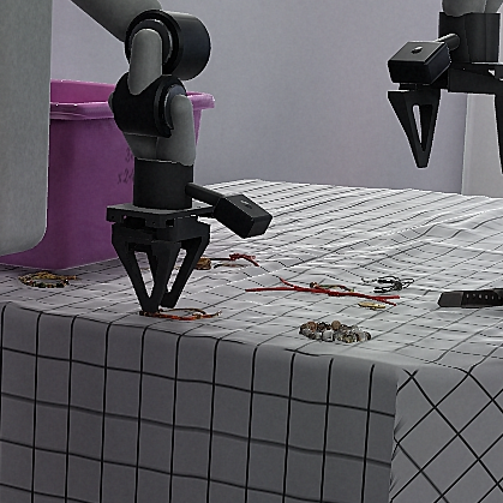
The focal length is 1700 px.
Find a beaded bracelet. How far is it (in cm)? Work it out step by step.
Pixel: (324, 335)
Edge pixels: (300, 329), (369, 333)
Apparent span = √((369 - 300)² + (333 - 329)²) = 69 px
True span ≈ 6.6 cm
Depth = focal length × true span / apparent span = 1700 × 6.6 / 69 = 162.6 cm
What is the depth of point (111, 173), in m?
1.88
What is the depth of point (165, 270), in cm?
160.1
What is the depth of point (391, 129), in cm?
348.2
